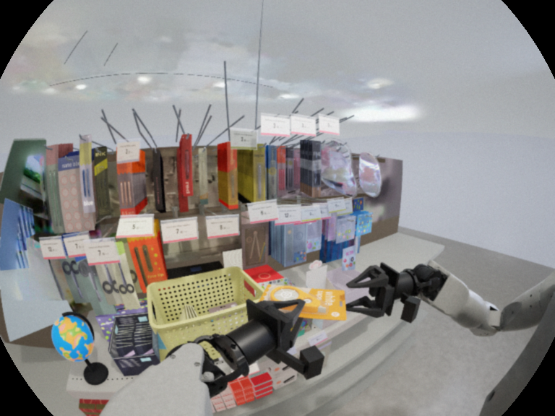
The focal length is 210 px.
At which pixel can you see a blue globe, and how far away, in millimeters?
(78, 335), 283 millimeters

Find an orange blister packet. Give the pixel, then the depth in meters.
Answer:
(314,304), 0.339 meters

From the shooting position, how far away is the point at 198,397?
0.127 metres

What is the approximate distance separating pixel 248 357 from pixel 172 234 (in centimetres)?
35.1

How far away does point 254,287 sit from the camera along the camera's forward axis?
0.565 metres

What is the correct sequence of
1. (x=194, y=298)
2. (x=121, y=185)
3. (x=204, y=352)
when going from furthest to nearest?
(x=194, y=298) > (x=121, y=185) > (x=204, y=352)

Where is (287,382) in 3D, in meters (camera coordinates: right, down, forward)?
(0.043, 0.721, 0.662)

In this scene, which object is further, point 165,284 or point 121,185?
point 165,284

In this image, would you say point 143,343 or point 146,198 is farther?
point 146,198

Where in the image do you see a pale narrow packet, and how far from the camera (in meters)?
[204,193], 0.620 meters

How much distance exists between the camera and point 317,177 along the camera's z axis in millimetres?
742

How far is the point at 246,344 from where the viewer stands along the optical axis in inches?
9.17

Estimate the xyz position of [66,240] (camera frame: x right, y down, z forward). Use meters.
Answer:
(-0.531, 0.081, 0.335)

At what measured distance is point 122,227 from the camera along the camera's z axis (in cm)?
38.0

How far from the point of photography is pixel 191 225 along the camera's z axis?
0.488 metres

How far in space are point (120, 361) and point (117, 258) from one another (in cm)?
30.8

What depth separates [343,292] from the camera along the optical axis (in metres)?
0.402

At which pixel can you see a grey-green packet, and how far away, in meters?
(57, 209), 0.335 meters

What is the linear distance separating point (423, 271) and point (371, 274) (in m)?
0.148

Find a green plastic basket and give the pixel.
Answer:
(165, 325)

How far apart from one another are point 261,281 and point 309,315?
1.278ft

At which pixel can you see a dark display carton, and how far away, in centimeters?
(132, 368), 37.1 centimeters

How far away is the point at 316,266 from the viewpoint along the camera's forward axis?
28.68 inches
